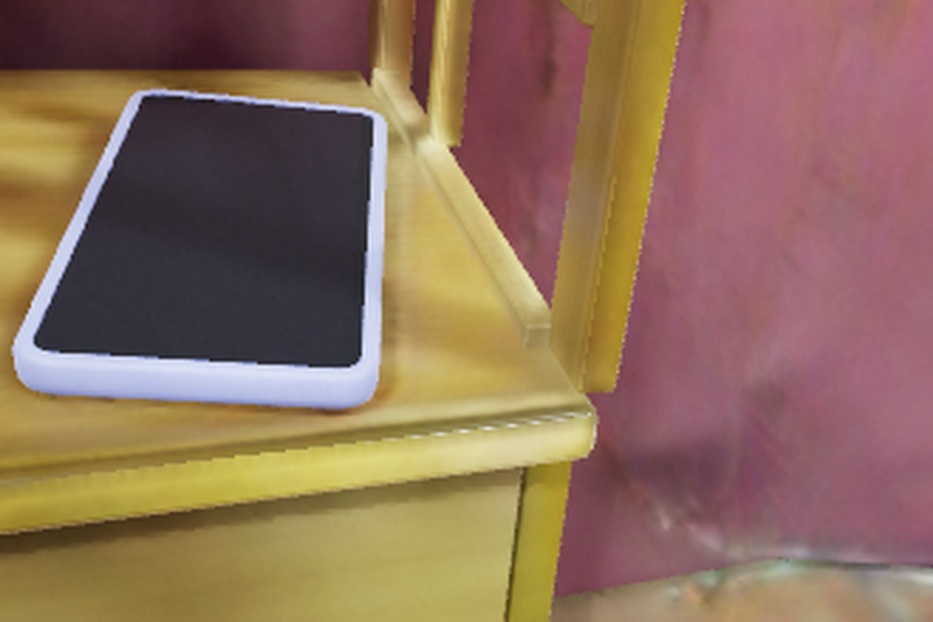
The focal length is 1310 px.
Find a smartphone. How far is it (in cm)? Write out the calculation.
Location: (264, 233)
Opposite edges: (62, 240), (381, 256)
Apparent size = √((381 − 62)² + (256 − 240)²) = 319 px
True size ≈ 8.5 cm
Depth = focal length × true size / apparent size = 1310 × 8.5 / 319 = 34.9 cm
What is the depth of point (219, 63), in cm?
54.5
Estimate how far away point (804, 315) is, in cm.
73.5
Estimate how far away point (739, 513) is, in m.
0.84
